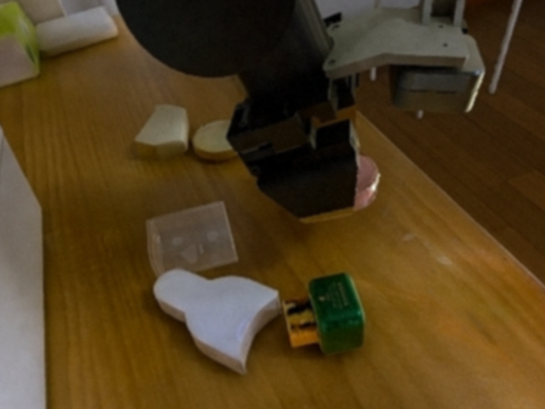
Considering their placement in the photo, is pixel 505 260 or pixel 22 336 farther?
pixel 505 260

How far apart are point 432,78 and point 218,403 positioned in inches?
8.55

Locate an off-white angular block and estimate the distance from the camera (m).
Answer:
(159, 134), 0.437 m

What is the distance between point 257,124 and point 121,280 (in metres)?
0.176

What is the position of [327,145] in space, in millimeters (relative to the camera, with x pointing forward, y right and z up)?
(238, 29, 31)

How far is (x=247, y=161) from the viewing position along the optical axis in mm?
252

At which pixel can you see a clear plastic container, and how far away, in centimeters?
(182, 250), 31.5 centimeters

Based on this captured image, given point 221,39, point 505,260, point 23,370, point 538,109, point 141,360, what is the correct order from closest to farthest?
point 221,39 → point 23,370 → point 141,360 → point 505,260 → point 538,109

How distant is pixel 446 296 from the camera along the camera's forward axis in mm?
300

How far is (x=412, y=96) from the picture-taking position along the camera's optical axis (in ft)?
0.756

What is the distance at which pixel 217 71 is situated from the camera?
156mm

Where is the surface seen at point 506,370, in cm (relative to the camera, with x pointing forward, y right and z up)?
(25.9, 14.0, -9.9)

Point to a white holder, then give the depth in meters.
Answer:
(233, 315), 0.282 meters

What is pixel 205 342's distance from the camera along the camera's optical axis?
0.885 ft

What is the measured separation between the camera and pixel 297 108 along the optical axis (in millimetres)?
235

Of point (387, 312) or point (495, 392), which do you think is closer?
point (495, 392)

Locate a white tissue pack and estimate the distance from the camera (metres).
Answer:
[72, 38], 0.654 metres

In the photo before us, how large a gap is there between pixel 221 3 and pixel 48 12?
0.674 m

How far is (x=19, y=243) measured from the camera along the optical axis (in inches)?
12.06

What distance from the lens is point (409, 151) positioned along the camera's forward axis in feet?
5.220

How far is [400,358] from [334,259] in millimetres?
88
